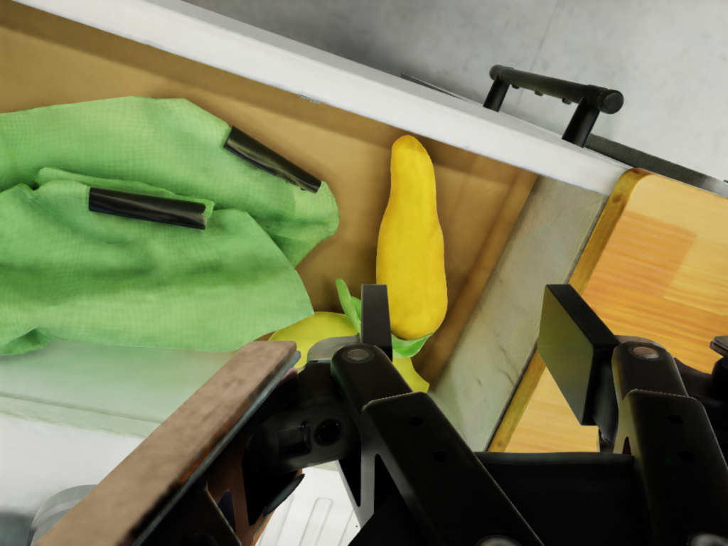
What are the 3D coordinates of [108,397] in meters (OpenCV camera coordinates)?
(-0.112, 0.055, 0.260)

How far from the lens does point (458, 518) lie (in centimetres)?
7.6

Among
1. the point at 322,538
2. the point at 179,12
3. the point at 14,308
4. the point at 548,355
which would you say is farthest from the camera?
the point at 322,538

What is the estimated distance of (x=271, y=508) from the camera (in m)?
0.115

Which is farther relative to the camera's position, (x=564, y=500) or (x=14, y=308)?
(x=14, y=308)

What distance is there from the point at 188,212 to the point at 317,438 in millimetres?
175

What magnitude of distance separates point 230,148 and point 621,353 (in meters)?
0.196

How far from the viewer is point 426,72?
757 mm

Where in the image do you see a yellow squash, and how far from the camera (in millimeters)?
(416, 233), 276 millimeters

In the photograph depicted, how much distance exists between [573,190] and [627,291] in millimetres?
51

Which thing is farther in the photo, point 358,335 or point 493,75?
point 493,75

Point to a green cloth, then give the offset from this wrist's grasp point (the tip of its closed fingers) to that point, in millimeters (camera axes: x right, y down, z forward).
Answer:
(189, 274), offset (-109, -10, 103)

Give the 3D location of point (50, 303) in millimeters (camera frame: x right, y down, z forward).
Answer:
(-130, 13, 247)

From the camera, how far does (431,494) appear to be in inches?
3.15

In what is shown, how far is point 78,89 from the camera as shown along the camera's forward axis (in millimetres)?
259

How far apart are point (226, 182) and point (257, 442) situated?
18.9 cm

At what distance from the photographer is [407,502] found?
85 millimetres

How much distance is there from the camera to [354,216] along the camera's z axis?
0.995 feet

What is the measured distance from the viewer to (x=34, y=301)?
0.245 metres
